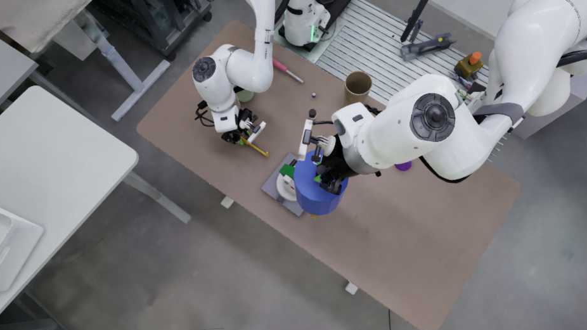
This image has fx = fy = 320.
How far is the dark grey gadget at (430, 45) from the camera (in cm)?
140.9
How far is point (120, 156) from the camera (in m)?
1.189
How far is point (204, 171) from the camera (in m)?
1.162
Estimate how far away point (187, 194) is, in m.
2.081
